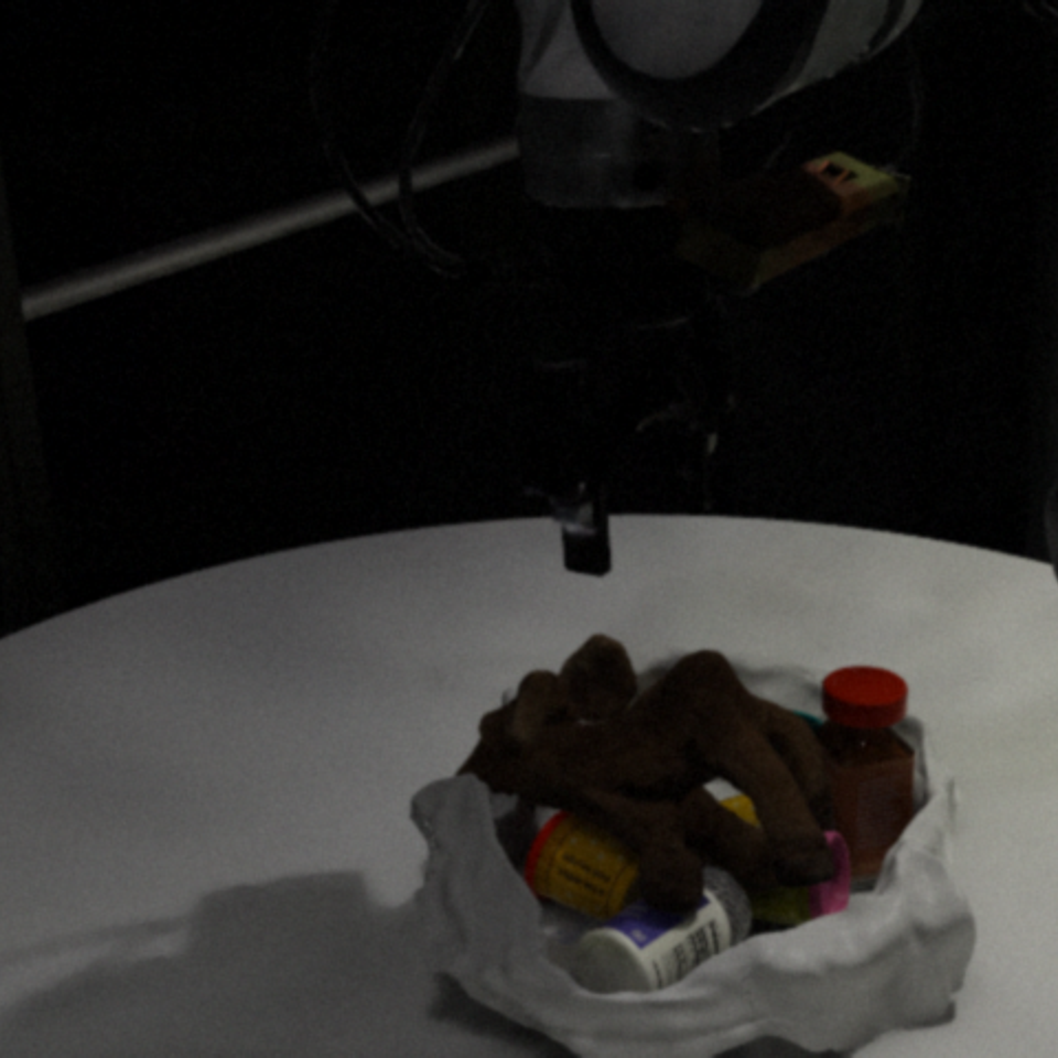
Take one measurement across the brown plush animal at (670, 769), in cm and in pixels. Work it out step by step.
Physical span ≈ 18.1 cm
Opposite edges: (527, 672), (832, 879)
Span in the image = √((832 - 527)² + (879 - 672)²) = 369 px
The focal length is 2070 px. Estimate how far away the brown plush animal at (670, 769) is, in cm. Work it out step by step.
Depth = focal length · physical span / span in the image = 2070 · 18.1 / 369 = 101.5 cm
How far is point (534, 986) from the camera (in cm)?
93.4
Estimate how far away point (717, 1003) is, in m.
0.93
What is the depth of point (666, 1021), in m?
0.93
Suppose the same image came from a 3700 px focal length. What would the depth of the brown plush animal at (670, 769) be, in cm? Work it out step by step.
Depth = focal length · physical span / span in the image = 3700 · 18.1 / 369 = 181.5 cm
